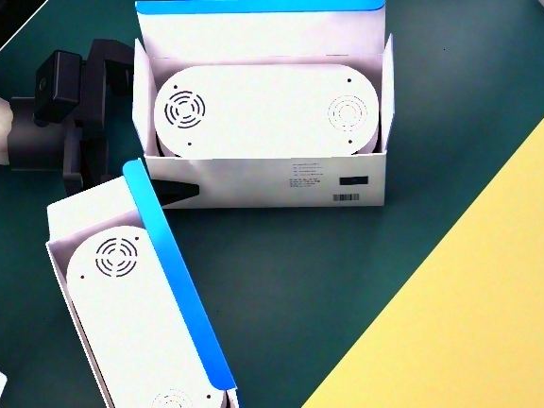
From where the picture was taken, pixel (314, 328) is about 1.35 meters away.
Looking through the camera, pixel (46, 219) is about 1.39 meters away.
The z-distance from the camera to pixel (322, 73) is 1.32 meters.
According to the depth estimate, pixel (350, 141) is 1.30 meters from the camera.
